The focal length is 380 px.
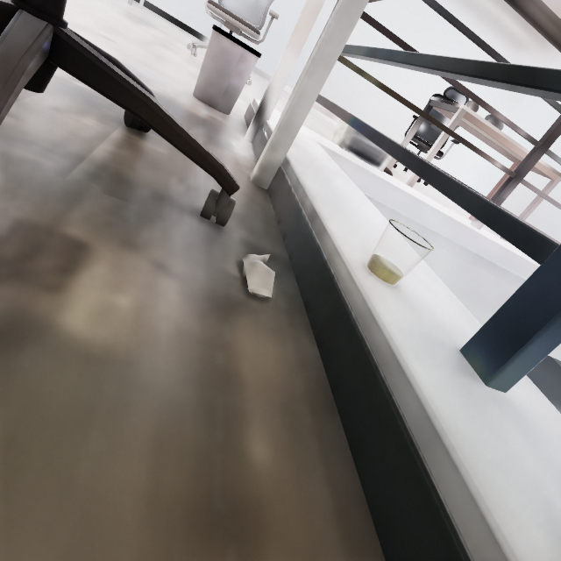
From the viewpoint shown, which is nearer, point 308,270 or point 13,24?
point 13,24

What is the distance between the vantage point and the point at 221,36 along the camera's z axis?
151.0cm

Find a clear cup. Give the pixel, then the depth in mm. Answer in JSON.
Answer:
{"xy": [404, 254], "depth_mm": 528}

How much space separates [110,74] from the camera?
536mm

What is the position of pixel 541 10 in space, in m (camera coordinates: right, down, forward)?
(1.124, -1.165, 1.635)

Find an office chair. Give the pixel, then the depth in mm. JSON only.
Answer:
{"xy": [40, 28], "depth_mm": 476}

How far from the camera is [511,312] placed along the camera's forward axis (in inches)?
17.35

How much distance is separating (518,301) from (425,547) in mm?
285

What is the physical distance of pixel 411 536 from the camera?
0.982 feet

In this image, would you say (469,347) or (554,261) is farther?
(469,347)

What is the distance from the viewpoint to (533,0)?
63.39 inches

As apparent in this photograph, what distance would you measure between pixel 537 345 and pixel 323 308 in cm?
25.7

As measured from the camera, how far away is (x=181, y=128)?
0.58 metres

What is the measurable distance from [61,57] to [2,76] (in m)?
0.18

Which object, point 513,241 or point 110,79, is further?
point 110,79

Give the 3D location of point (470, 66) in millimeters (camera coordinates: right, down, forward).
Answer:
(329, -372, 658)

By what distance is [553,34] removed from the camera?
169.4 centimetres

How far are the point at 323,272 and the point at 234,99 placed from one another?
135.6 centimetres

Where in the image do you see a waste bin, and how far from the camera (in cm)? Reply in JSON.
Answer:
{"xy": [241, 60], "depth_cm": 155.5}

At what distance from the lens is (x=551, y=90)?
0.49 metres

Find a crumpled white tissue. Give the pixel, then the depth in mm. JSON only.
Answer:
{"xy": [256, 272], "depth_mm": 564}
